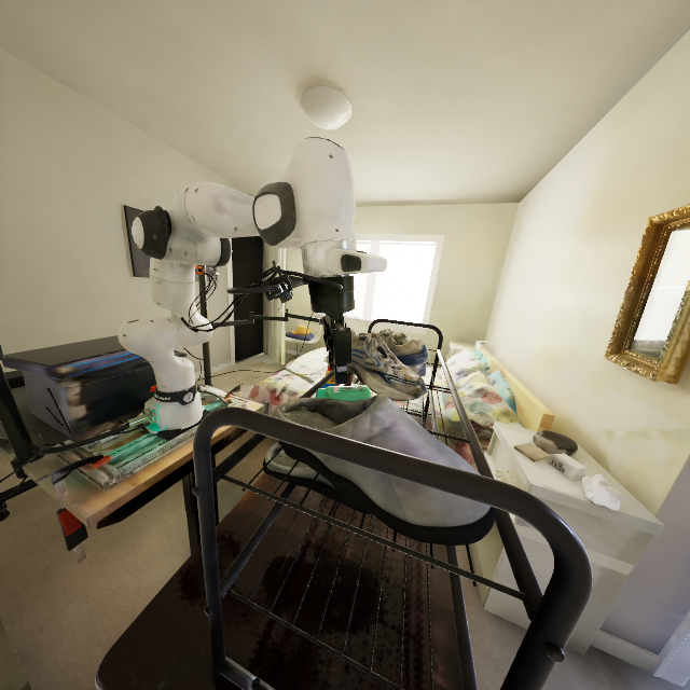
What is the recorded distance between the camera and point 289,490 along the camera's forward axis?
16.30 inches

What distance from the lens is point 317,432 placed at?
0.166 metres

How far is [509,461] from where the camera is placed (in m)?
1.035

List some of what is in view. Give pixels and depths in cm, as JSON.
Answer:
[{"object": "dark oval disc", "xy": [544, 443], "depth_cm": 100.3}, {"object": "white block", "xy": [565, 460], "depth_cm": 89.6}, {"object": "black metal rack", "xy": [571, 601], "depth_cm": 12.8}, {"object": "tissue", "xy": [603, 495], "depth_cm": 74.6}]

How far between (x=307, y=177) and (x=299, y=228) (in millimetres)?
63

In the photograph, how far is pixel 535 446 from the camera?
1012 mm

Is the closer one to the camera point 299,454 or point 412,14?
point 299,454

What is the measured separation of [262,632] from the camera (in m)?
0.340

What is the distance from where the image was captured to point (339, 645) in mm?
335

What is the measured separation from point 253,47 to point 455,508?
2074mm

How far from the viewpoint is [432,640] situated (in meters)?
0.348

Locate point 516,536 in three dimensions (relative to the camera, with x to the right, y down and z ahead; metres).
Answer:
(0.151, 0.168, 0.195)

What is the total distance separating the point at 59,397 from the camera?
0.746 m

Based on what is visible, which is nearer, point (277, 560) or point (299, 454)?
point (299, 454)

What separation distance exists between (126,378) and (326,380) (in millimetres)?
859

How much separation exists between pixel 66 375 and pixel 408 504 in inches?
42.62

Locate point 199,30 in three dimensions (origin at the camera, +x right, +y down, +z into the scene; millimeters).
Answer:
(-736, -1594, 1128)

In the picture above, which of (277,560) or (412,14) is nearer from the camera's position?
(277,560)
